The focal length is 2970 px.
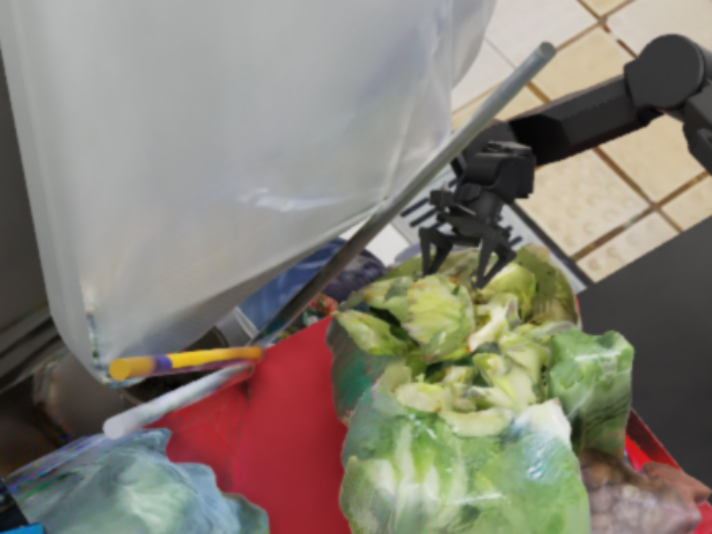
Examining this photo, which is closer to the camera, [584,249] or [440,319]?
[440,319]

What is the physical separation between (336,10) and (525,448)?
0.686m

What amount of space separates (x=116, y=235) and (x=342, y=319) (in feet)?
1.692

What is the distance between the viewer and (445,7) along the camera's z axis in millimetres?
4250

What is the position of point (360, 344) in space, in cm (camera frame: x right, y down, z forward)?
(0.7, 11.6, 447.5)

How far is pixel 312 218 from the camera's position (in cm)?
434.8

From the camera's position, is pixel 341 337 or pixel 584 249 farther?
pixel 584 249

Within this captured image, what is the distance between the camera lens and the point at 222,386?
445.1 centimetres

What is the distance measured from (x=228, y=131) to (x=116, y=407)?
1.017m

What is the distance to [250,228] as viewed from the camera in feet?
13.983

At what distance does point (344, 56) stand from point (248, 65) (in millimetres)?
185

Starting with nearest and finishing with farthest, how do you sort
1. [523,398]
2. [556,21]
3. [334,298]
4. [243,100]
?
1. [243,100]
2. [523,398]
3. [334,298]
4. [556,21]

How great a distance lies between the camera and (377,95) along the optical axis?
4233mm

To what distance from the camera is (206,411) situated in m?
4.634

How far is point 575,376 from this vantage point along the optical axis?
4284 mm

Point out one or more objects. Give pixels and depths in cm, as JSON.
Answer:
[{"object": "light grey pole", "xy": [137, 417], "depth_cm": 394.3}]

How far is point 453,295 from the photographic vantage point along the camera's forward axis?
14.480 ft

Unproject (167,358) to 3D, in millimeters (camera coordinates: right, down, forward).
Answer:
(-261, 127, 4105)
